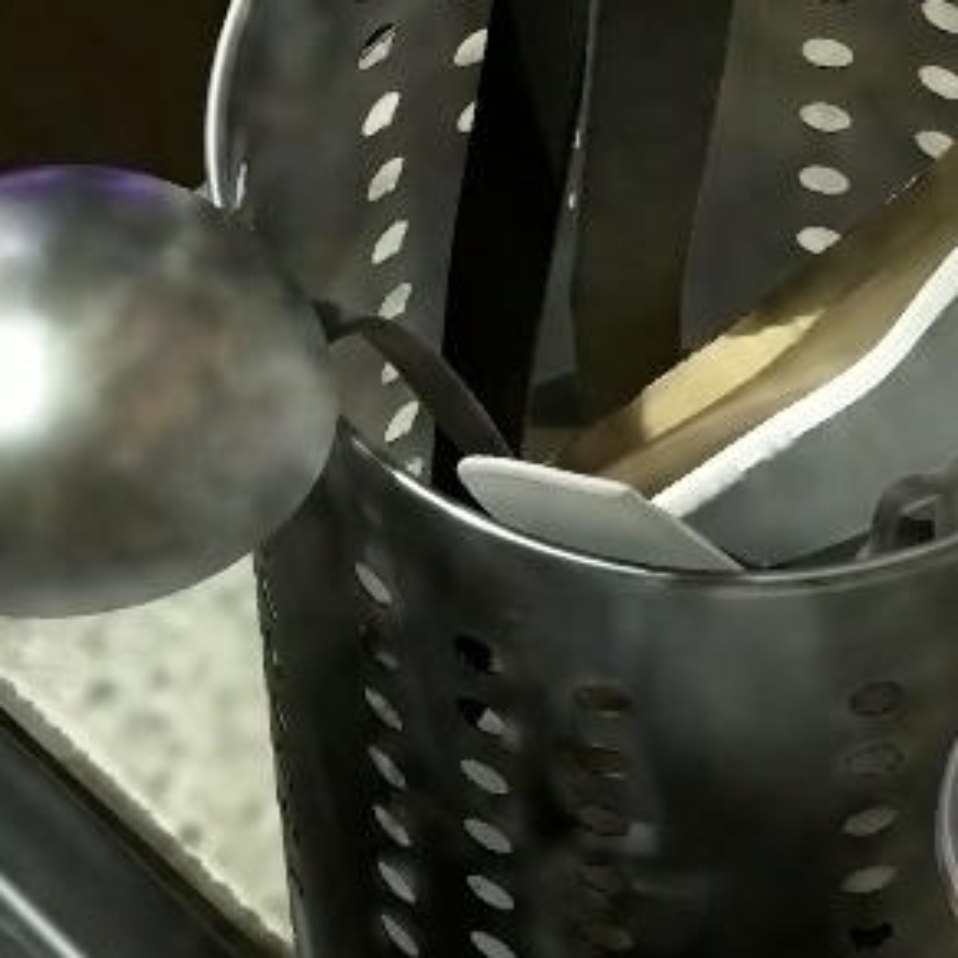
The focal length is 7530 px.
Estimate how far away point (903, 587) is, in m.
0.803
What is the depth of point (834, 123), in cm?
104.0
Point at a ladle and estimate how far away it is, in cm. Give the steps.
Position in the image: (14, 409)
Edges: (40, 168), (203, 581)
Size in the image = √((203 - 40)² + (581 - 168)²) = 444 px
Actual size ≈ 4.9 cm
Distance = focal length × actual size / size in the image = 7530 × 4.9 / 444 = 83.1 cm
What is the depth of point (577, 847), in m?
0.857
